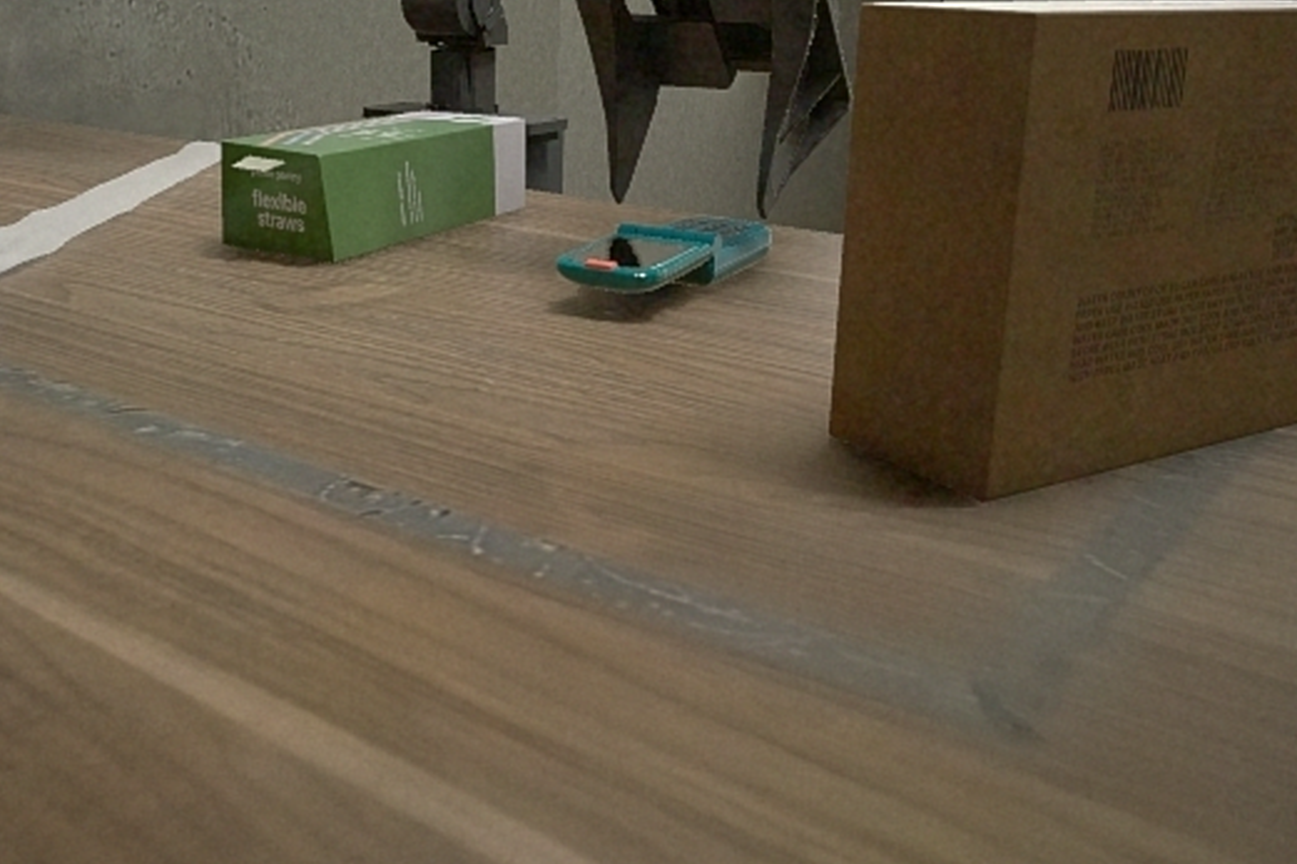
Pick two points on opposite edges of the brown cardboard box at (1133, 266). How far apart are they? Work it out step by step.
Physical size ≈ 14.3 cm
Edge pixels: (1133, 0), (1133, 464)
Size in pixels = 464 - 0 = 464 px
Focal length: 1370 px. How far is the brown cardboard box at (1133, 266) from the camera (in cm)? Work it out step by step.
Depth = focal length · physical size / size in pixels = 1370 · 14.3 / 464 = 42.2 cm
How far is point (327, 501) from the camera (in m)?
0.39
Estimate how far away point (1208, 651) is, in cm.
31.3
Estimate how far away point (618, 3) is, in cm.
67.3
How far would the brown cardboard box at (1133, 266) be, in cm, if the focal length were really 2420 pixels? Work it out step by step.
Depth = focal length · physical size / size in pixels = 2420 · 14.3 / 464 = 74.6 cm
